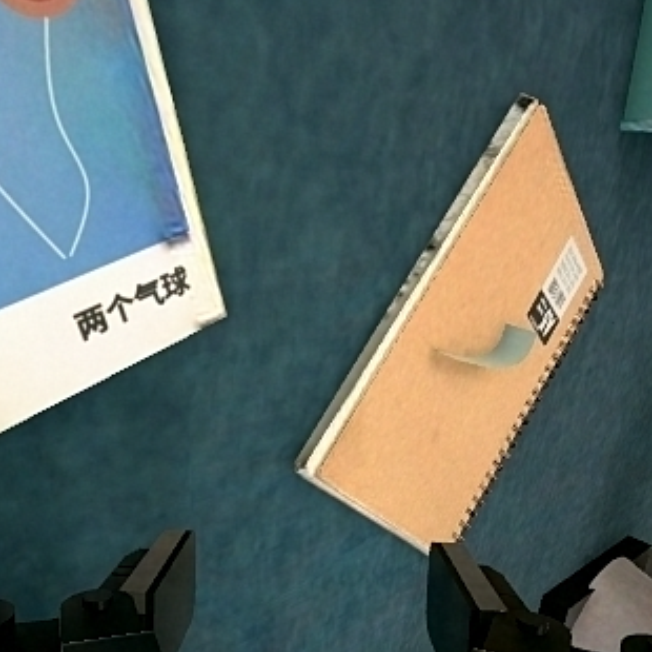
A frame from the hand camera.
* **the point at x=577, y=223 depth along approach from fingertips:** 24.1 cm
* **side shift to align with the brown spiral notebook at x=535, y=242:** right: 11.9 cm
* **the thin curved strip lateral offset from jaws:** right: 10.4 cm
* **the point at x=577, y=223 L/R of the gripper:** right
